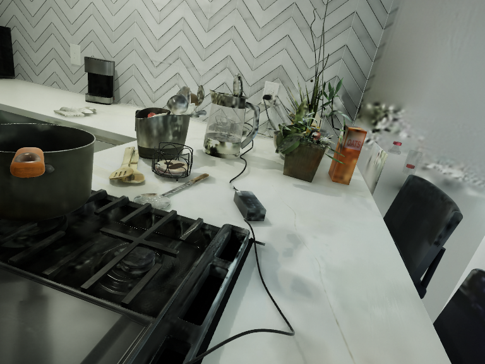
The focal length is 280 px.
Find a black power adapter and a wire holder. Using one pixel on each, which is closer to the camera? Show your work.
Black power adapter: at (245, 198), depth ≈ 72.5 cm
Wire holder: at (152, 167), depth ≈ 83.8 cm
Depths: 72.5 < 83.8
Closer: black power adapter
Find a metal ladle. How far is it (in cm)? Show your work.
Location: (175, 107)
Opposite edges: (166, 104), (188, 104)
Size in pixels = 188 − 166 = 22 px
Physical size ≈ 6.4 cm
Distance from the camera = focal length × physical size / size in pixels = 280 × 6.4 / 22 = 81.5 cm
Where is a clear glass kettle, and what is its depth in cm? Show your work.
Location: (225, 125)
Opposite edges: (229, 154), (237, 73)
Size in pixels = √((237 − 229)² + (154 − 73)²) = 81 px
Physical size ≈ 30.7 cm
Distance from the camera = focal length × physical size / size in pixels = 280 × 30.7 / 81 = 106.1 cm
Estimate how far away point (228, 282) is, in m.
0.44
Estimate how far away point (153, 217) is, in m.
0.61
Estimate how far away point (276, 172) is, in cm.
108.1
